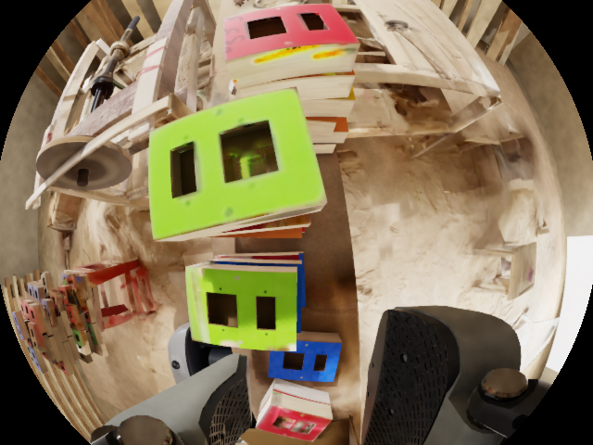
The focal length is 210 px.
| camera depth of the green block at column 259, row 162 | 0.150 meters |
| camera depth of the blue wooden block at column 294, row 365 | 0.314 meters |
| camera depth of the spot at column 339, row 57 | 0.138 meters |
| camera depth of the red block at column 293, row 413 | 0.239 meters |
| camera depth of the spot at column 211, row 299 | 0.215 meters |
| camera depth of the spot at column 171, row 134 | 0.117 meters |
